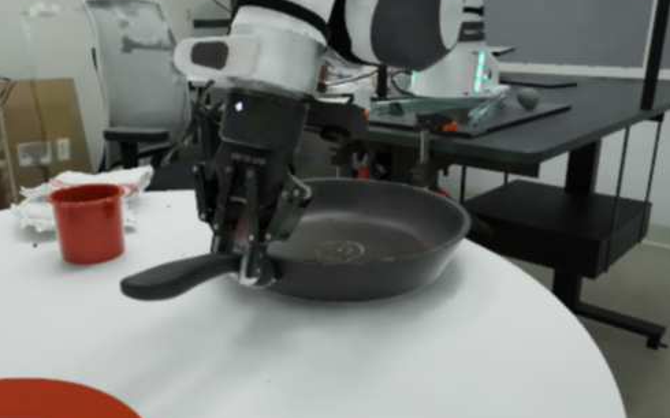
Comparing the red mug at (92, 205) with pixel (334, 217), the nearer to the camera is the red mug at (92, 205).
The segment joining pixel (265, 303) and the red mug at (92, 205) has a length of 24.6 cm.
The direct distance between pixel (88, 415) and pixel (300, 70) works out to 31.6 cm.
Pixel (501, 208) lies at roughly 182.2 cm from the camera.
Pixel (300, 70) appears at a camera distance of 50.8 cm.
